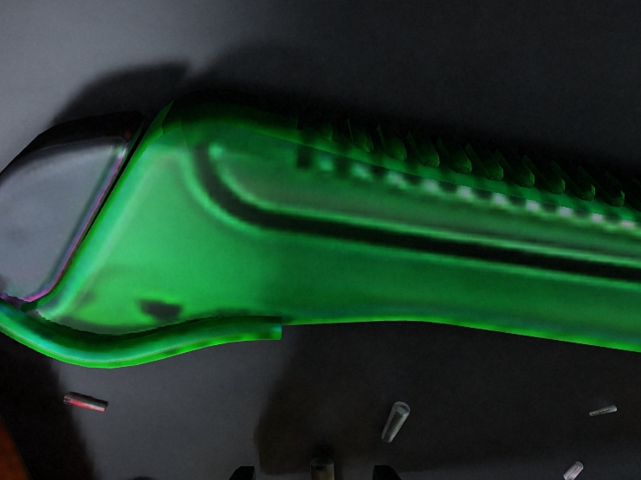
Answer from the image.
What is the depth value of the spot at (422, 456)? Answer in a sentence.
Relative to the camera, the spot at (422, 456) sits at a depth of 111 mm.
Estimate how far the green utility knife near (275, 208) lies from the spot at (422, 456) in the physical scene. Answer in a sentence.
The direct distance between the spot at (422, 456) and the green utility knife near (275, 208) works out to 70 mm.
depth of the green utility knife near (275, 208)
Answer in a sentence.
The green utility knife near (275, 208) is at a depth of 65 mm.
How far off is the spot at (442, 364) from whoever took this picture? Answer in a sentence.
The camera is separated from the spot at (442, 364) by 98 mm.
